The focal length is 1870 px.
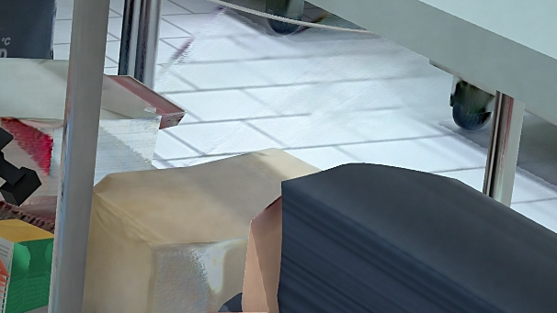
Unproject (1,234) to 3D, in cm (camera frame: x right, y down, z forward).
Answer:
(-36.6, 10.3, 246.6)

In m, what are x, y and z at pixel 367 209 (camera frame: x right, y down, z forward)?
(0.088, 0.053, 1.861)

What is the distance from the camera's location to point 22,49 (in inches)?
126.31

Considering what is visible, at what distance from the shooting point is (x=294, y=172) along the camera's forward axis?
8.493 feet

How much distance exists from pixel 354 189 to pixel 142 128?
76.8 centimetres

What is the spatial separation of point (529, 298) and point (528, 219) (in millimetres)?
294

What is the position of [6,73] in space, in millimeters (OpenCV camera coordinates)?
(-396, -121, 2725)

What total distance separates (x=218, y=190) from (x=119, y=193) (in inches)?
5.42

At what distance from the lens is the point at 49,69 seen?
9.146 ft

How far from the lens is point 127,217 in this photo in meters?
2.39

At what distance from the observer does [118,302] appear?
2.41m

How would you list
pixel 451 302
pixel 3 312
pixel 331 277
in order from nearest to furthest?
pixel 451 302 → pixel 331 277 → pixel 3 312

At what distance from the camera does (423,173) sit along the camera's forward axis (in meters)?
2.06

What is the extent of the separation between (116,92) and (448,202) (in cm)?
89.4

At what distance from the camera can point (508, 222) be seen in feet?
6.32

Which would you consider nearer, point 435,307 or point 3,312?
point 435,307

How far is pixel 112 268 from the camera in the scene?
2414mm

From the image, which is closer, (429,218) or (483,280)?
(483,280)

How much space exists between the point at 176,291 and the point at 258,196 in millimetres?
218

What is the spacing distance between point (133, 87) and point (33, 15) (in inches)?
18.10

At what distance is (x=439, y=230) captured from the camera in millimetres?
1831

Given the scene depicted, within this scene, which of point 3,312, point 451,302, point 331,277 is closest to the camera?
point 451,302
